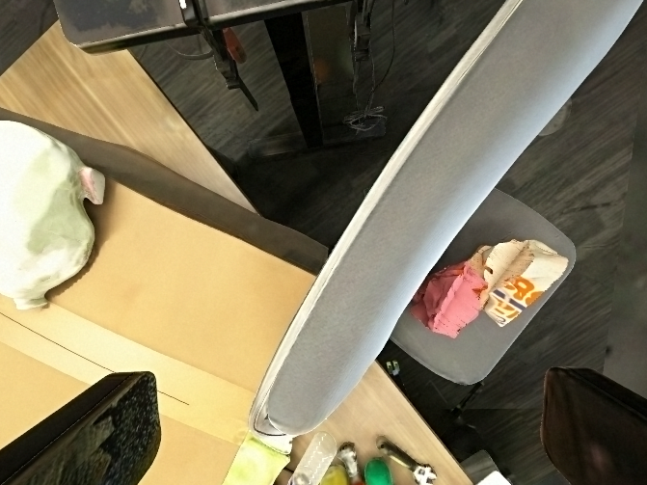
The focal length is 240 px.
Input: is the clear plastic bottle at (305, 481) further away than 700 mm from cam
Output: No
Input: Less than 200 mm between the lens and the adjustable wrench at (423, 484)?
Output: No
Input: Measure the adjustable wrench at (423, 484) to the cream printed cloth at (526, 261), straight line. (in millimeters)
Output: 563 mm
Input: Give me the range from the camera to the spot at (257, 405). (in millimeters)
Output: 172 mm
